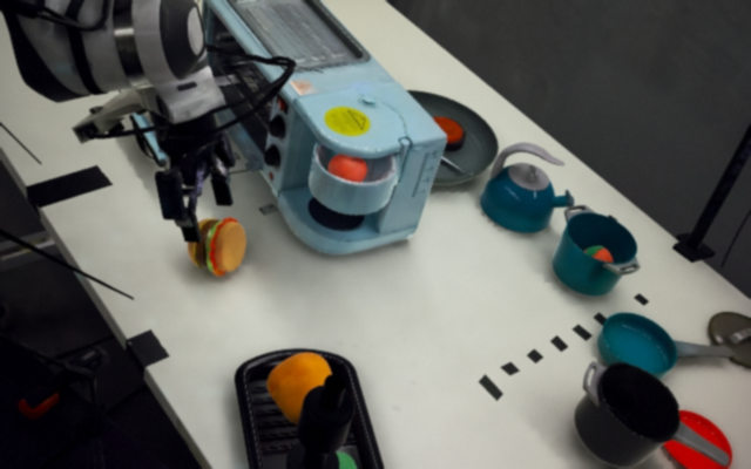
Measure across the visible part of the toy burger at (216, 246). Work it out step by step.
Real size ≈ 7.7 cm
Edge pixels: (206, 268), (231, 218)
Size in the image = √((231 − 206)² + (268 − 218)²) = 56 px
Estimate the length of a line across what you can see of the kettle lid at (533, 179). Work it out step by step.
Real size ≈ 7.0 cm
Edge pixels: (509, 167), (547, 186)
Size in the image = √((547 − 509)² + (186 − 167)²) = 42 px
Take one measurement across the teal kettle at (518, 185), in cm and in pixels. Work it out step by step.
Real size ≈ 12.7 cm
Edge pixels: (491, 172), (561, 207)
Size in the image = √((561 − 491)² + (207 − 172)²) = 78 px
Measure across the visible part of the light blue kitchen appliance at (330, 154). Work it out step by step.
Real size ≈ 26.1 cm
Edge pixels: (279, 210), (398, 82)
Size in the image = √((398 − 279)² + (210 − 82)²) = 175 px
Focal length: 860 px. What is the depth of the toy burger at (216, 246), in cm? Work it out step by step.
Depth = focal length × real size / size in the image = 860 × 7.7 / 56 = 118.2 cm
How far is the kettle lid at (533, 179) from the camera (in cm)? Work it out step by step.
Depth = focal length × real size / size in the image = 860 × 7.0 / 42 = 143.3 cm
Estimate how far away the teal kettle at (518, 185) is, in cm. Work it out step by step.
Depth = focal length × real size / size in the image = 860 × 12.7 / 78 = 140.0 cm
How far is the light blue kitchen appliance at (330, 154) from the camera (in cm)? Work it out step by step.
Depth = focal length × real size / size in the image = 860 × 26.1 / 175 = 128.3 cm
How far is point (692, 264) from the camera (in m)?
1.447
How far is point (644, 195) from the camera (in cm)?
185.7
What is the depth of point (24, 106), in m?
1.379
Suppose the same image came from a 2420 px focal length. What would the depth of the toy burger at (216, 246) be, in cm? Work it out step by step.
Depth = focal length × real size / size in the image = 2420 × 7.7 / 56 = 332.8 cm
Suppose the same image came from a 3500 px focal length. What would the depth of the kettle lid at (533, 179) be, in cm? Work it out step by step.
Depth = focal length × real size / size in the image = 3500 × 7.0 / 42 = 583.3 cm
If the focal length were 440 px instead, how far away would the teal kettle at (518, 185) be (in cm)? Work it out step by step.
Depth = focal length × real size / size in the image = 440 × 12.7 / 78 = 71.6 cm
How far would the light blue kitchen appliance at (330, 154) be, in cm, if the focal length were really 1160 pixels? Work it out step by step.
Depth = focal length × real size / size in the image = 1160 × 26.1 / 175 = 173.0 cm
